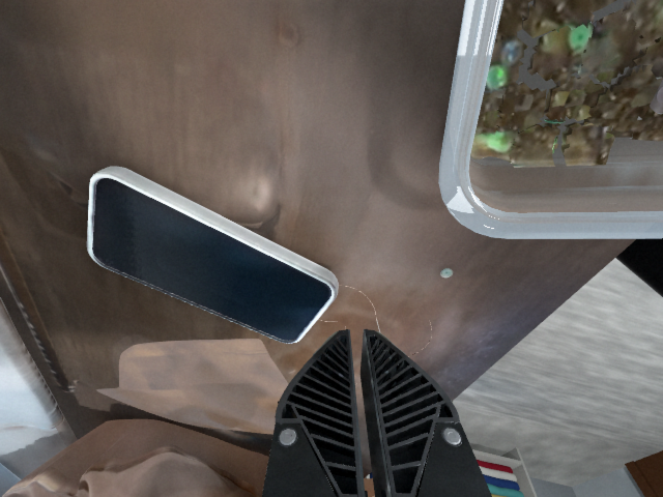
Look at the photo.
- jaw tip to the white-edged phone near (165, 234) distance: 131 millimeters
